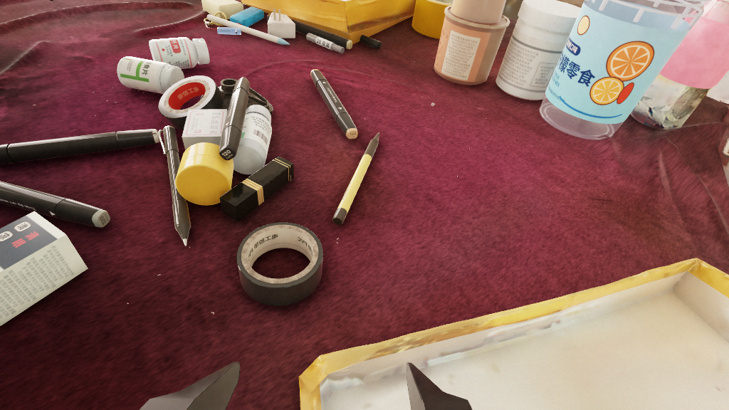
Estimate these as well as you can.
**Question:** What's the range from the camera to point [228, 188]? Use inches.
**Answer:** 11.7 inches

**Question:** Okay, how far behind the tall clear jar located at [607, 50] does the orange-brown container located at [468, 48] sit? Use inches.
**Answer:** 4.3 inches

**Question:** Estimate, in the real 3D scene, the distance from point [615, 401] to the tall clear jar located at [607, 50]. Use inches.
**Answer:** 13.4 inches

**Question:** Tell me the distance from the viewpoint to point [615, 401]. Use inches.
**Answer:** 8.8 inches

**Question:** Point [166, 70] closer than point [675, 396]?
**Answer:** no

